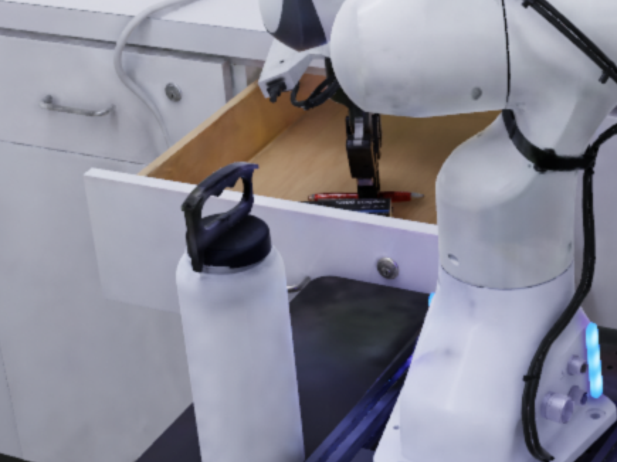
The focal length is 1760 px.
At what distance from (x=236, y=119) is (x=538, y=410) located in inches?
31.40

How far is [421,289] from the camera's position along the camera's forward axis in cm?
176.6

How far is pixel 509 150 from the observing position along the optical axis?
1.37 meters

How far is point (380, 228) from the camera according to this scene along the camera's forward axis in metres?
1.75

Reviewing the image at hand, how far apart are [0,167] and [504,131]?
1.17 m

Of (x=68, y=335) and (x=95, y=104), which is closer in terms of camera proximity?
(x=95, y=104)

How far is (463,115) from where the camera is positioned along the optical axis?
221.2cm

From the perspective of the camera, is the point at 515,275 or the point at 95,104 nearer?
the point at 515,275

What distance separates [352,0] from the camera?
1.33 meters

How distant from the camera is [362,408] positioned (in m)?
1.53

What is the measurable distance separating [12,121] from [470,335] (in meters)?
1.11

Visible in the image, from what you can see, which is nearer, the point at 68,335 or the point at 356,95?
the point at 356,95

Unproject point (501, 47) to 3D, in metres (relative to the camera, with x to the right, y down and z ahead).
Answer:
(0.142, -0.136, 1.306)

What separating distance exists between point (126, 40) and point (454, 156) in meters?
0.85

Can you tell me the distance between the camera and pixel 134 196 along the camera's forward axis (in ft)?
6.21

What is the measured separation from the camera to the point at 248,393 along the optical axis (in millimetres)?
1441

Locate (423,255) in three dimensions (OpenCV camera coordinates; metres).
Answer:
(0.114, 0.025, 1.745)
